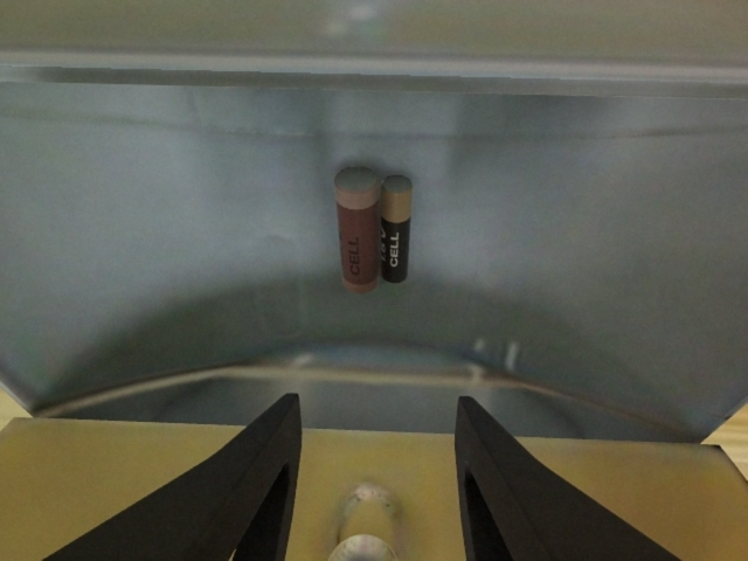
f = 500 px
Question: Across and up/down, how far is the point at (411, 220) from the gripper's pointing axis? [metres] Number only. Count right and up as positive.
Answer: +0.010, +0.018

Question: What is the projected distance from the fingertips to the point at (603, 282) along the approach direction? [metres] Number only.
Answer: 0.055

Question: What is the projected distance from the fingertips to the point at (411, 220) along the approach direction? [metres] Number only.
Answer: 0.082

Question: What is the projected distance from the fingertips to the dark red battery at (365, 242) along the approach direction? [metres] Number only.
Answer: 0.070

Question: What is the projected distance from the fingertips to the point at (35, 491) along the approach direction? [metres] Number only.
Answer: 0.007

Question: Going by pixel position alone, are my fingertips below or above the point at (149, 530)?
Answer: above

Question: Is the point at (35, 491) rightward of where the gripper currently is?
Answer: no

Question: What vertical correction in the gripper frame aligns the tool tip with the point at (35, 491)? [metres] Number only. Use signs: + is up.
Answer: -0.036

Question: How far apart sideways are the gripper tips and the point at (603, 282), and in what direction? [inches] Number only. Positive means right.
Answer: +2.8

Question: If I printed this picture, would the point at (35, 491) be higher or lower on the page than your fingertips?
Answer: lower

